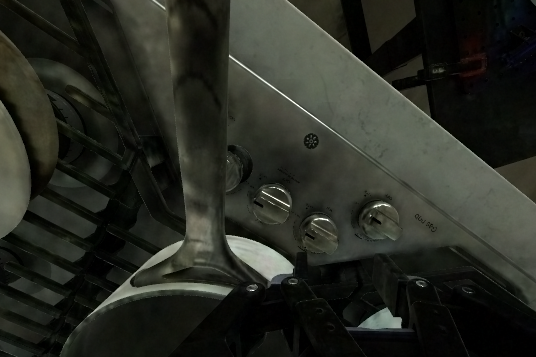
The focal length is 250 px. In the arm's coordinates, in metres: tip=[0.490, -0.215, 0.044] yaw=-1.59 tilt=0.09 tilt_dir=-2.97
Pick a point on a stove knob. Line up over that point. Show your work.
Stove knob: pixel (266, 198)
Going straight down, the gripper lands at: (318, 203)
Offset right in the image ≈ -0.057 m
Offset up in the image ≈ 0.016 m
Image right, in the arm's axes = (cos(yaw), sin(yaw)) = (cos(-1.59), sin(-1.59)) = (-0.019, -1.000)
Image up, in the arm's axes = (-sin(yaw), cos(yaw)) = (1.000, -0.019)
Move = offset right * image right + offset up * image up = -0.057 * (-0.019, -1.000) + 0.016 * (1.000, -0.019) = (0.017, 0.057) m
New position = tip + move = (0.490, -0.215) + (0.017, 0.057) = (0.507, -0.158) m
Distance to move = sqrt(0.017^2 + 0.057^2) = 0.059 m
Lined up to begin with (within 0.02 m)? 0.059 >= 0.02, so no
